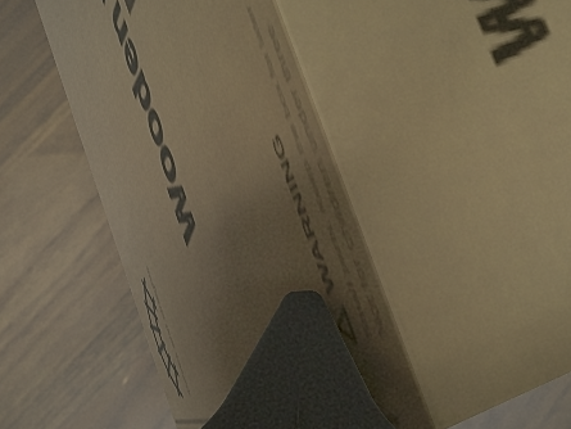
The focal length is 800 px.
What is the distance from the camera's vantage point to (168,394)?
220mm

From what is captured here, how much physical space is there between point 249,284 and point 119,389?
0.17m

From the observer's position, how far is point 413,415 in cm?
9.8

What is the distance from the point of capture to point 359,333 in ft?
0.34

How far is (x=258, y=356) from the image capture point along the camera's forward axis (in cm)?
9.0

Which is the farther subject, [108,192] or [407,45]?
[108,192]

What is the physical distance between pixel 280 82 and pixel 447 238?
3.0 cm

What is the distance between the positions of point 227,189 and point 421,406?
54 millimetres

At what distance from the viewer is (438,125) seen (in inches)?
4.05

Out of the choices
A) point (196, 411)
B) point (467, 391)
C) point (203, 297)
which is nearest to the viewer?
point (467, 391)

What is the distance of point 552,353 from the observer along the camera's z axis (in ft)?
0.33

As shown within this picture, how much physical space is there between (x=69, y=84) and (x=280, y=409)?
0.17 meters

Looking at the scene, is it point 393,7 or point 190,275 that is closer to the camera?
point 393,7

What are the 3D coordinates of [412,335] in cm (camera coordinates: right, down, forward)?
(1.5, 1.4, 9.6)

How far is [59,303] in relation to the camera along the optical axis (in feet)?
0.96

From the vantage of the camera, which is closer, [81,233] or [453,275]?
[453,275]

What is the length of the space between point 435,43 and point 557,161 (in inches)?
0.89

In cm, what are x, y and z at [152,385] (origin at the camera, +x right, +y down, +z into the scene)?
(-4.7, 6.0, 28.7)

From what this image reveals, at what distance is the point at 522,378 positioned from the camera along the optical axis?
99mm

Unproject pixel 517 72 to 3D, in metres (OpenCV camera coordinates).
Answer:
(0.032, -0.019, 0.108)

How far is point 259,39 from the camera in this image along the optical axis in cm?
10.8

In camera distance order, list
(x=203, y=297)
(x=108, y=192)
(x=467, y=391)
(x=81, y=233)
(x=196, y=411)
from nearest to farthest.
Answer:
(x=467, y=391)
(x=203, y=297)
(x=196, y=411)
(x=108, y=192)
(x=81, y=233)
